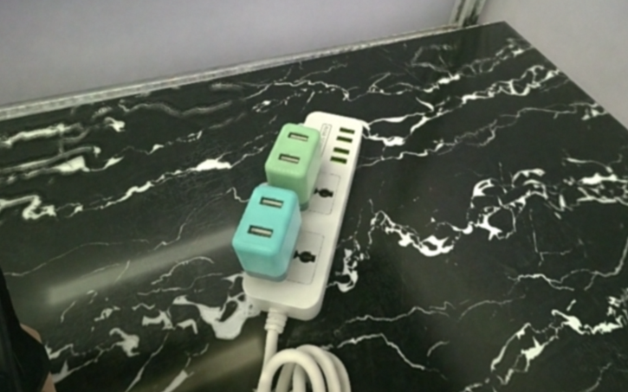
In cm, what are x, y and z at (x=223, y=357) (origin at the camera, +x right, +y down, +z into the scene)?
(-5.2, 9.8, 23.1)

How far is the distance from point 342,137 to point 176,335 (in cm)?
17.8

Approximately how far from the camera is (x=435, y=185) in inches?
11.38

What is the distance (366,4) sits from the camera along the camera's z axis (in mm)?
428

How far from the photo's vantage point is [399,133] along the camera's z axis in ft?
1.049

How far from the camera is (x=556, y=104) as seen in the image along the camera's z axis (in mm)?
338

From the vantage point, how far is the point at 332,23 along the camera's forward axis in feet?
1.438

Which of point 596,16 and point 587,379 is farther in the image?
point 596,16

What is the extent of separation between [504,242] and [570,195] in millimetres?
87

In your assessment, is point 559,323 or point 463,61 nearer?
point 559,323

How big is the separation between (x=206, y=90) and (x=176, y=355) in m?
0.237

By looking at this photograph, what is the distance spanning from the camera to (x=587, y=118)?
12.84 inches

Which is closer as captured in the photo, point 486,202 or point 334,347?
point 334,347

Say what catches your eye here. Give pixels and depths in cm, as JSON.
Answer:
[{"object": "green block", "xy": [299, 171], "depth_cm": 20.6}, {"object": "light blue block", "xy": [265, 231], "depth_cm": 18.9}]

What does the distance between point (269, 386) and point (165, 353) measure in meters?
0.074

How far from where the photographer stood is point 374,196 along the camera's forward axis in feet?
0.936

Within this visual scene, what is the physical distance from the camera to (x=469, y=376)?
0.217m

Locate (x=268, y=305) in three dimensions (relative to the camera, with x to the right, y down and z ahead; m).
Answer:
(-0.026, 0.067, 0.226)
